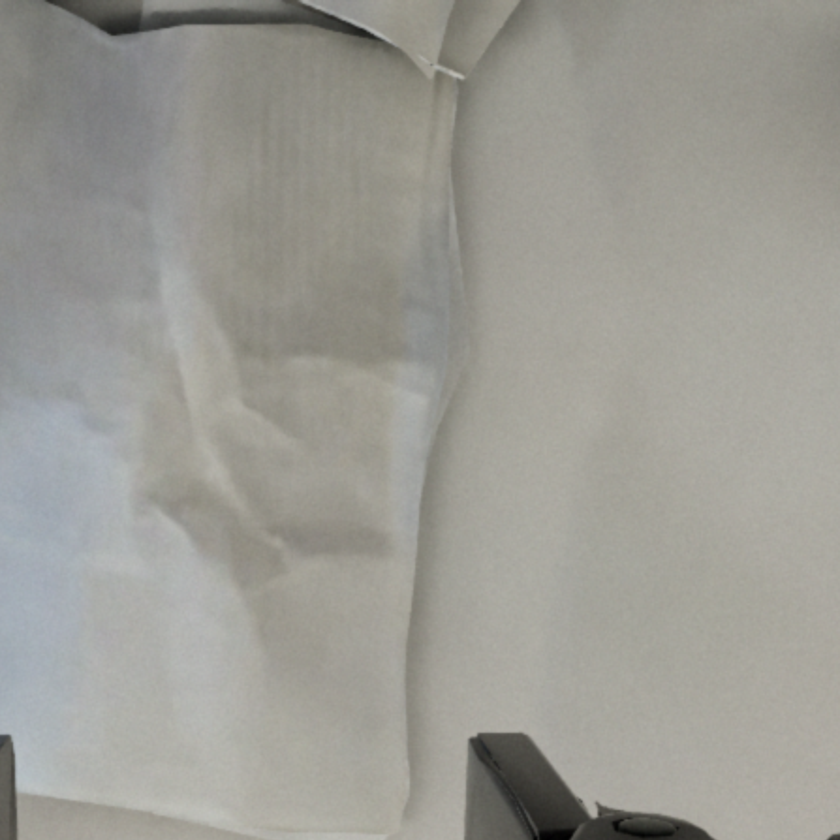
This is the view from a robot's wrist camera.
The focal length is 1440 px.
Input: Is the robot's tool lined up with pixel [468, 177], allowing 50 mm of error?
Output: No
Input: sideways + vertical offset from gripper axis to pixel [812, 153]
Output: Right: 110 mm, up: 95 mm
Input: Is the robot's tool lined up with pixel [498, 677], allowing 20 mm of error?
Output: No
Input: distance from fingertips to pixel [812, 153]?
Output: ~189 mm
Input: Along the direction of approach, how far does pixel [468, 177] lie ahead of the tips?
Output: ~123 mm
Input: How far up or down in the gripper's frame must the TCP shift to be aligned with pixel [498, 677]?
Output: Down: 10 mm
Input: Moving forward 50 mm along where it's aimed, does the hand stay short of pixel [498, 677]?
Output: Yes
